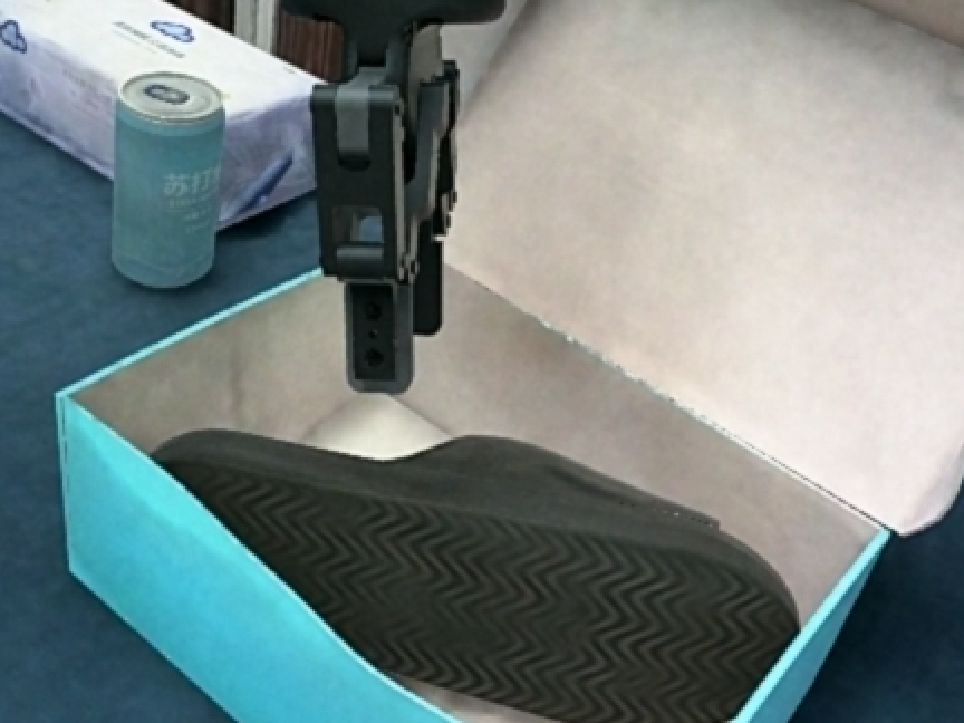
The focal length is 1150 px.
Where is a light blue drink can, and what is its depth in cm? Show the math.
Location: (172, 246)
Opposite edges: (166, 287), (170, 71)
Size in pixels = √((170 − 166)² + (287 − 71)²) = 216 px
True size ≈ 12.2 cm
Distance = focal length × true size / size in pixels = 1150 × 12.2 / 216 = 65.0 cm
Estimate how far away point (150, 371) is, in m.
0.489
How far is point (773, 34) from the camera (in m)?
0.548
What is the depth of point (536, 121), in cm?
57.5
